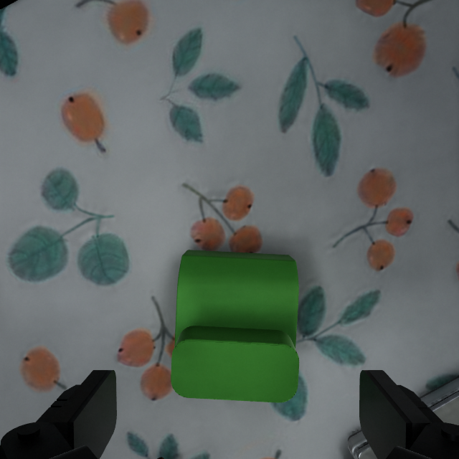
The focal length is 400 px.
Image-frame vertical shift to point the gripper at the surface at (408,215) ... Up
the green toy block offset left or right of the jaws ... Left: 0.4 centimetres
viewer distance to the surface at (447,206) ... 23.7 centimetres
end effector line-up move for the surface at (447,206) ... Right: 12.5 centimetres and up: 6.7 centimetres
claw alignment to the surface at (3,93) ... Left: 13.6 centimetres and up: 13.3 centimetres
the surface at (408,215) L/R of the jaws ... Right
